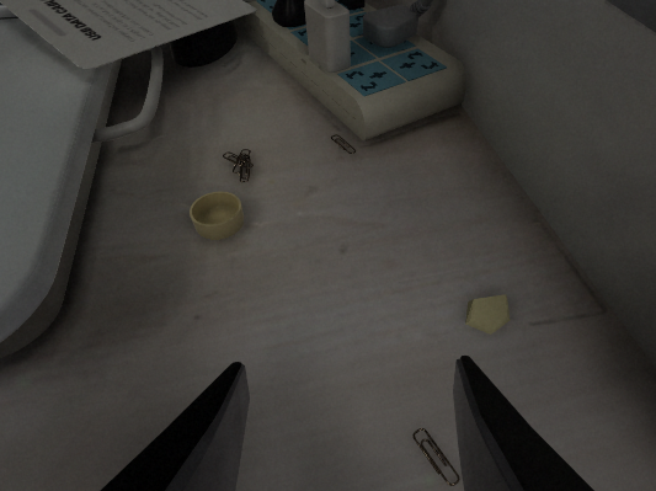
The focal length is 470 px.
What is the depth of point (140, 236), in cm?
28.7
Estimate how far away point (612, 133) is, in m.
0.228
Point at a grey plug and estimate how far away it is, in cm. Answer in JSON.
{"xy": [380, 22], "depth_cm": 37.5}
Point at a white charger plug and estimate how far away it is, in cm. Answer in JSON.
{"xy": [331, 58], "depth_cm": 34.9}
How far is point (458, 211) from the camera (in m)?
0.303
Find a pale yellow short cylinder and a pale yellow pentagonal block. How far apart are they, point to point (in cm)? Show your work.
Pale yellow short cylinder: pixel (212, 207), depth ≈ 30.0 cm
Pale yellow pentagonal block: pixel (490, 316), depth ≈ 24.6 cm
Offset across the image ≈ 17.4 cm
Depth offset = 30.0 − 24.6 = 5.4 cm
Distance = √(offset across the image² + depth offset²) = √(17.4² + 5.4²) = 18.2 cm
